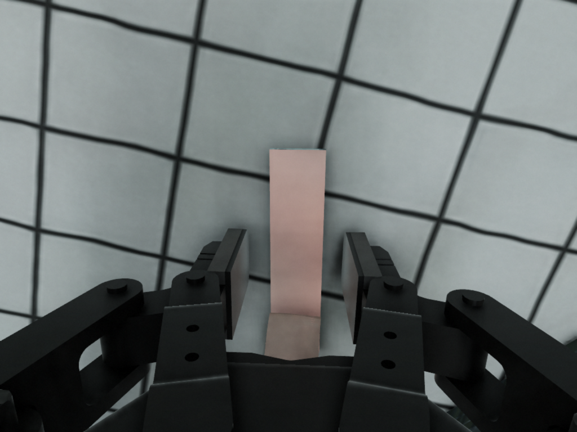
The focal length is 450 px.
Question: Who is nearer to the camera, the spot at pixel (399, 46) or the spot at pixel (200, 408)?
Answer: spot at pixel (200, 408)

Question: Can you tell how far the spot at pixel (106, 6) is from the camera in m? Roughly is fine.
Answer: 0.14

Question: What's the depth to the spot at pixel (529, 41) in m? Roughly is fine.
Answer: 0.14

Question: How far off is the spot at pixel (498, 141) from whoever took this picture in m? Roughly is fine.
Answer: 0.15

